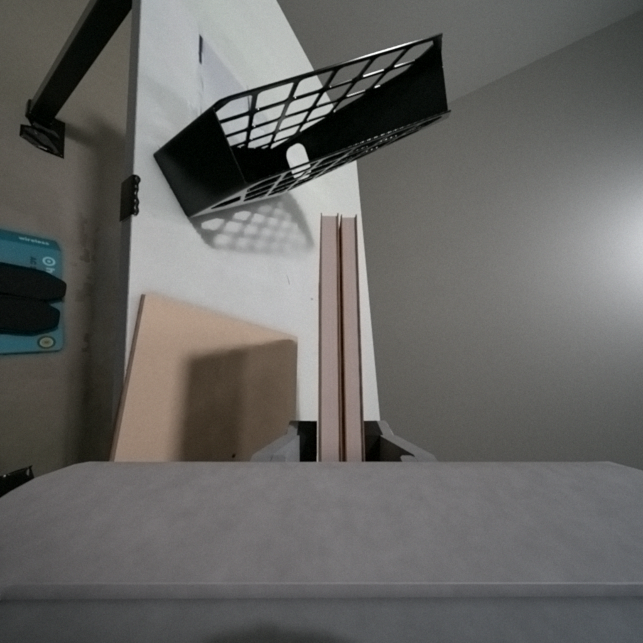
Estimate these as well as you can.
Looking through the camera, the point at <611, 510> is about 6.5 centimetres away.
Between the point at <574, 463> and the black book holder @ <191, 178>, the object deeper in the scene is the black book holder @ <191, 178>.
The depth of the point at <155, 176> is 28.3 centimetres.
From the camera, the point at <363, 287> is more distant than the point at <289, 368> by 44.9 centimetres.
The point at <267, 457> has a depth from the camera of 9.8 centimetres.
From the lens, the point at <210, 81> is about 37.2 centimetres away.
